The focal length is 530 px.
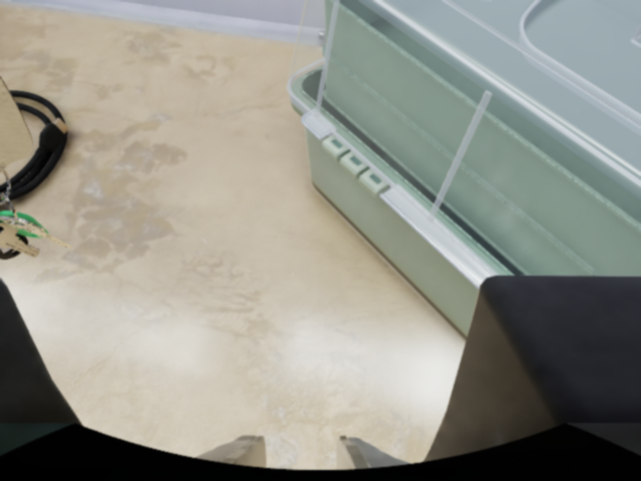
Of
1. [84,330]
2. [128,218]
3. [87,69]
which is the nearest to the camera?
[84,330]

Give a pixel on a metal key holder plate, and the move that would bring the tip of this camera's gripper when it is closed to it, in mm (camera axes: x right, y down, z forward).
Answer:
[10,133], offset (-156, -99, 148)

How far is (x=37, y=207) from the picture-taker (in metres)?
0.47

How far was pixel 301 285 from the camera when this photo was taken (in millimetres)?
425

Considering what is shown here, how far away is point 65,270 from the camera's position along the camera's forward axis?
436 mm

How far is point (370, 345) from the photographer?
39.7 cm

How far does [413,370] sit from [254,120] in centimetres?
28.7

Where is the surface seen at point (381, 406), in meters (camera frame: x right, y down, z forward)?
(0.042, 0.116, 0.372)

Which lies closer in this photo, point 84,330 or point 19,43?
point 84,330

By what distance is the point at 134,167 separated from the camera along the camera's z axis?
19.46 inches

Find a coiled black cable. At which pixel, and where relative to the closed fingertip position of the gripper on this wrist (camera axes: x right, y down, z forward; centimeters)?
[54,133], offset (-24.4, -14.3, 36.9)

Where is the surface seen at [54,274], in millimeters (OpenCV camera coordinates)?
(-217, 27, 434)

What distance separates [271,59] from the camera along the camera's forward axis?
575 mm

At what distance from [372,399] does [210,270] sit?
0.17 meters

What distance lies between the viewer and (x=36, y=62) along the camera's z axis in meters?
0.58

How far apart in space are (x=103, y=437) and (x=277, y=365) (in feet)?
1.26

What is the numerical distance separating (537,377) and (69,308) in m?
0.45

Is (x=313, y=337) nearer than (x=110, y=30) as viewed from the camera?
Yes

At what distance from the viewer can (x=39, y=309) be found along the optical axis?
417 mm
